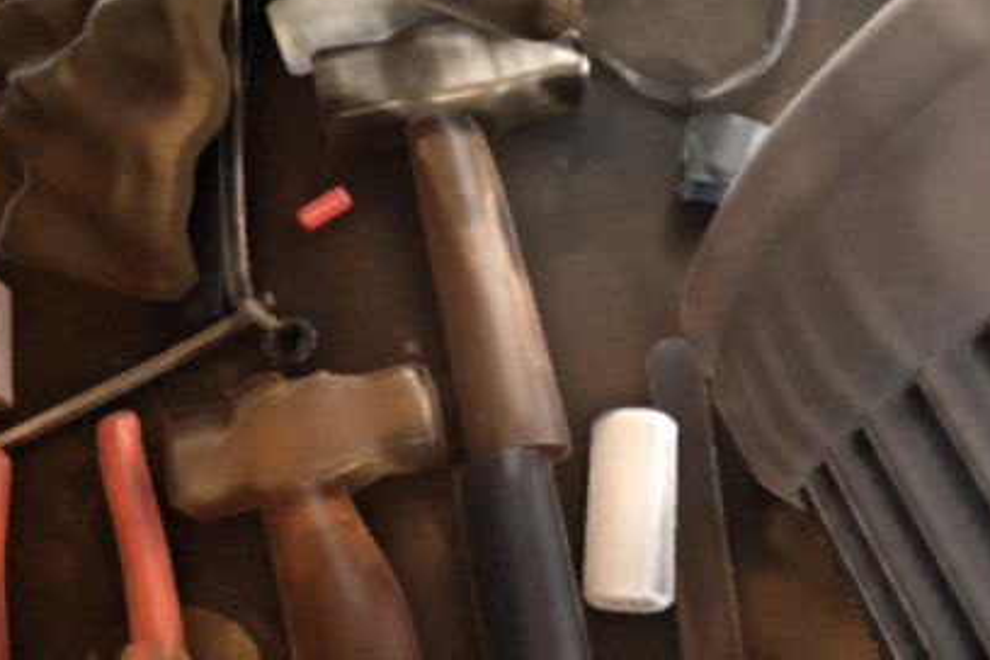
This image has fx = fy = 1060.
The real-world width of the white cylinder seen at column 636, row 442 is close to 23 millimetres.
Measured in 3D, the distance from the red handled pliers seen at column 149, row 561 to the hammer seen at column 357, row 440 is 62 millimetres.
